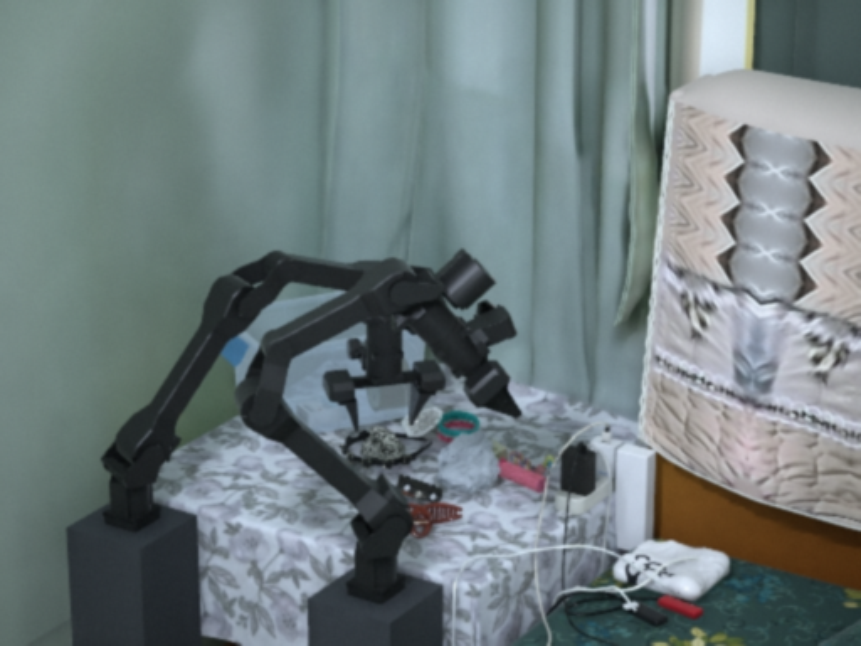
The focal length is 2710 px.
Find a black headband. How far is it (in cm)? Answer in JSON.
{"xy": [364, 433], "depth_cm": 436.3}
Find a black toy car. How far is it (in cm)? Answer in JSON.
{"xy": [414, 488], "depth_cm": 413.5}
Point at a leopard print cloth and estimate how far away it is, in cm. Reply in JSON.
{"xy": [387, 444], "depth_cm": 426.9}
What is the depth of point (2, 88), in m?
3.94
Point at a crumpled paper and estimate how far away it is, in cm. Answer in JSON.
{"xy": [464, 466], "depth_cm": 416.7}
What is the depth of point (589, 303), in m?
4.40
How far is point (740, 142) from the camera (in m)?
3.92
